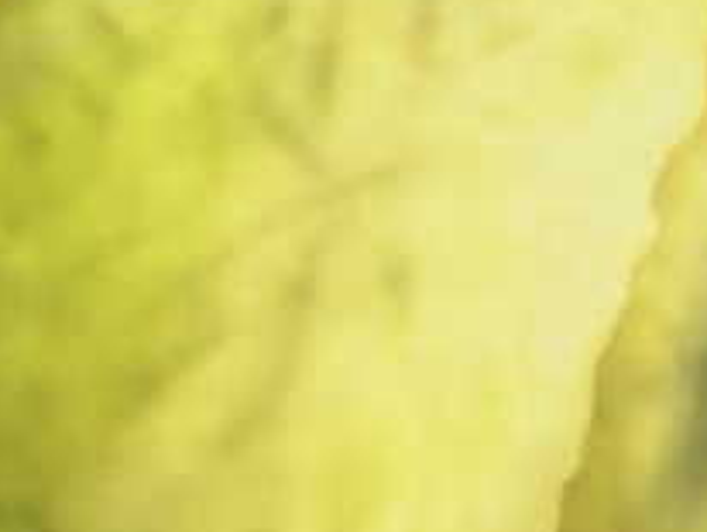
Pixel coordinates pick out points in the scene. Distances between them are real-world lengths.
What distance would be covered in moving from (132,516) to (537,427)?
0.150 ft

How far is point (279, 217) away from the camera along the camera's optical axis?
15.9cm

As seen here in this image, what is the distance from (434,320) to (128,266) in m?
0.033

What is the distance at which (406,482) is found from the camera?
16.0 cm

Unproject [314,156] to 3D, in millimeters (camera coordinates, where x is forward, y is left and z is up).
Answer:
(161, 4, 12)

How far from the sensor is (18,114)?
17.0cm

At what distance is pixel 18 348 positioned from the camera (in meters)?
0.162

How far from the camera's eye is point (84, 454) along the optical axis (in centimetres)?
16.0

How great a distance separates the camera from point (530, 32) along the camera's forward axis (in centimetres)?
16.8

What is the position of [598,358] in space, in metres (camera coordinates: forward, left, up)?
(0.182, -0.030, -0.011)

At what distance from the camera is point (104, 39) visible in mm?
171

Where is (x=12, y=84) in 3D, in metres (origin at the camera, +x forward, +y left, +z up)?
(0.175, 0.039, 0.021)

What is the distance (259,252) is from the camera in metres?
0.159

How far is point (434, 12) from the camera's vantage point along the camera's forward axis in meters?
0.166
